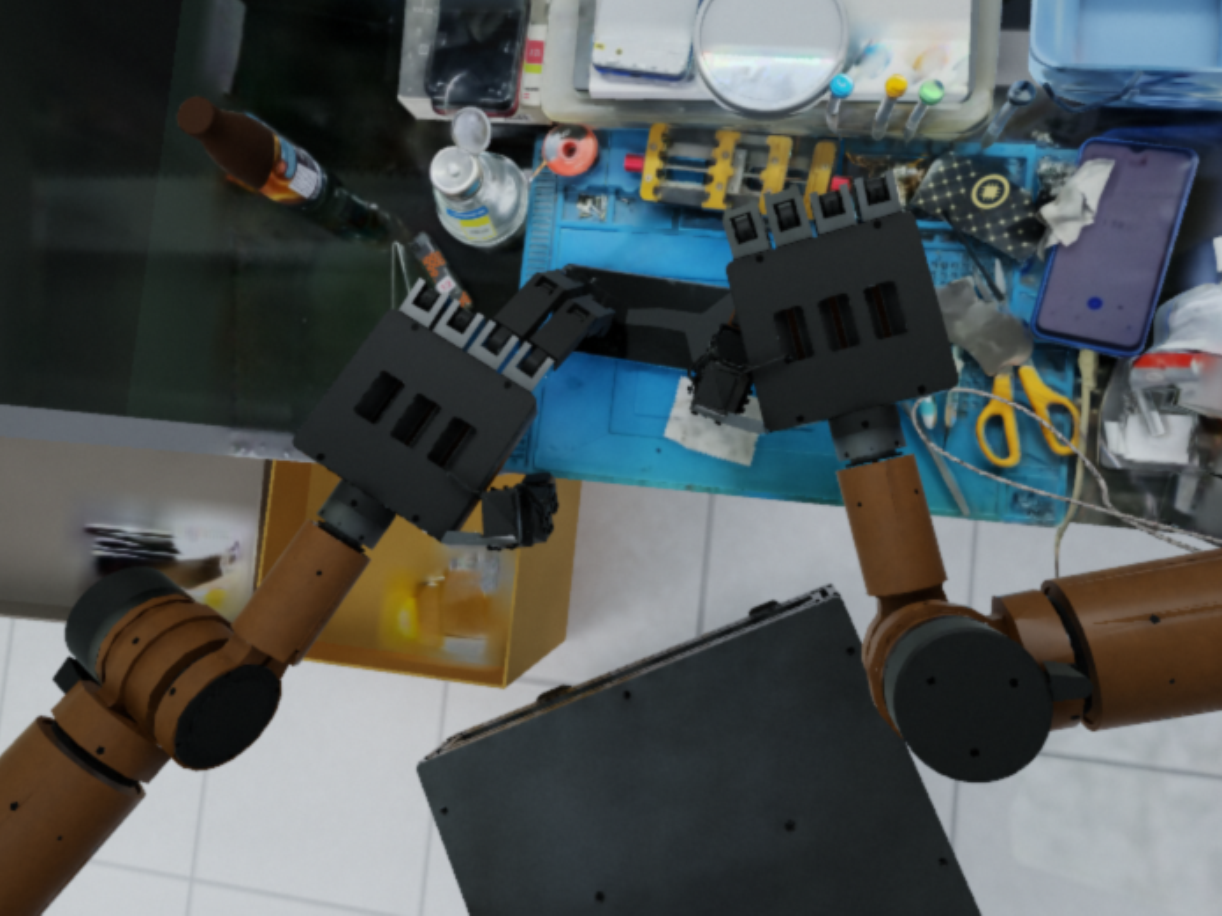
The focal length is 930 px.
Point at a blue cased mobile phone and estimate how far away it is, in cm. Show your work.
Position in the image: (1120, 292)
Opposite edges: (1084, 348), (1141, 142)
Size in pixels = sqrt((1141 - 1084)**2 + (348 - 142)**2) = 214 px
Actual size ~ 16.2 cm
Depth = focal length * actual size / size in pixels = 930 * 16.2 / 214 = 70.4 cm
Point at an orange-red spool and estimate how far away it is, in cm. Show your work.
Position in the image: (570, 152)
Opposite edges: (541, 152), (600, 152)
Size in pixels = 600 - 541 = 59 px
Actual size ~ 5.0 cm
Depth = focal length * actual size / size in pixels = 930 * 5.0 / 59 = 78.8 cm
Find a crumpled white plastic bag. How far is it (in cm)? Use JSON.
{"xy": [1201, 312], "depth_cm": 66.9}
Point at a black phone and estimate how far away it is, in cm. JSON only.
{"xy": [466, 34], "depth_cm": 75.9}
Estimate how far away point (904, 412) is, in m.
0.741
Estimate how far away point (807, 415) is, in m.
0.607
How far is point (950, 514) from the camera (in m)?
0.730
